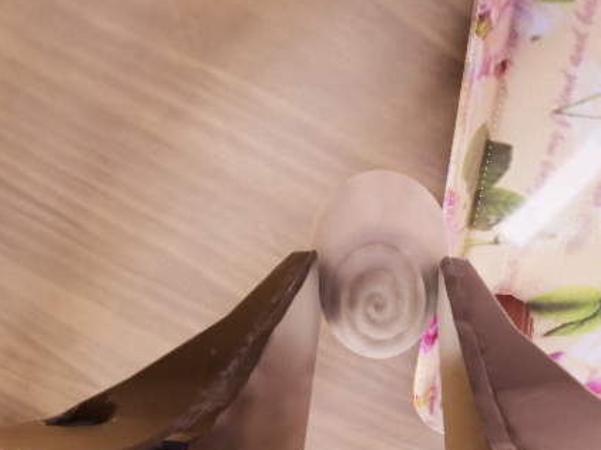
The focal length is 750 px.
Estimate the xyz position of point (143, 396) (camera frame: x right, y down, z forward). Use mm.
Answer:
(-18, 19, 83)

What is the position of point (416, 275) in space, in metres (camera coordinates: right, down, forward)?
(0.021, 0.009, 0.135)

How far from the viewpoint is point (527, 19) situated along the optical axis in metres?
0.168

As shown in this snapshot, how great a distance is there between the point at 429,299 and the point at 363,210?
0.072 feet

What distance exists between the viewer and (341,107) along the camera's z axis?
198 mm

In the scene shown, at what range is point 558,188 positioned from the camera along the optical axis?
19.5cm

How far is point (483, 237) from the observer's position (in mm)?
209

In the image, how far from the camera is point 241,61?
19.5cm

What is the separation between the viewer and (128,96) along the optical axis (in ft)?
0.677

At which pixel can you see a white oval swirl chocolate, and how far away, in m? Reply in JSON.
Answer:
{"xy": [376, 251], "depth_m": 0.132}

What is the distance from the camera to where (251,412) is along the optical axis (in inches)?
3.60

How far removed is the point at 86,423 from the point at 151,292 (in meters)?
0.177

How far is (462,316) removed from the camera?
108 mm
